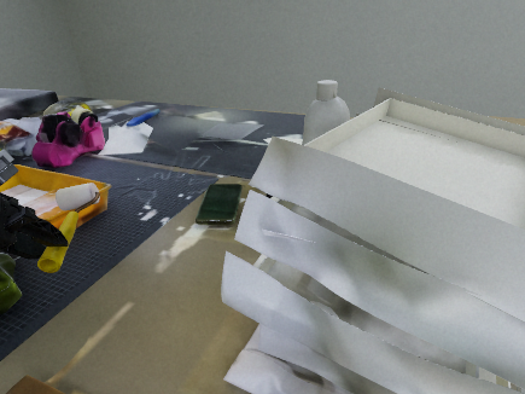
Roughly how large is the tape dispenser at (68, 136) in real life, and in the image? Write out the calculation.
Real size ~ 18.8 cm
Endpoints: (32, 147), (101, 127)
Apparent size = sqrt((101 - 32)**2 + (147 - 127)**2) = 72 px
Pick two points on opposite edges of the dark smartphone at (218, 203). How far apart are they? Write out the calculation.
Real size ~ 8.0 cm
Endpoints: (200, 203), (238, 205)
Apparent size = sqrt((238 - 200)**2 + (205 - 203)**2) = 38 px
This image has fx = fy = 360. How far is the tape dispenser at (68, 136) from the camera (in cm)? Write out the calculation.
Distance = focal length * real size / apparent size = 360 * 18.8 / 72 = 94.0 cm
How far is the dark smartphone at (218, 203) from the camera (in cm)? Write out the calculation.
Distance = focal length * real size / apparent size = 360 * 8.0 / 38 = 75.8 cm
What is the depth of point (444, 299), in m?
0.263
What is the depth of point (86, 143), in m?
1.036
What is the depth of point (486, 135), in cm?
47.1
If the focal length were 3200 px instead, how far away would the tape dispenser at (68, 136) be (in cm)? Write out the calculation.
Distance = focal length * real size / apparent size = 3200 * 18.8 / 72 = 835.6 cm
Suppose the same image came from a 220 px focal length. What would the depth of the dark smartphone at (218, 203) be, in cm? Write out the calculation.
Distance = focal length * real size / apparent size = 220 * 8.0 / 38 = 46.3 cm
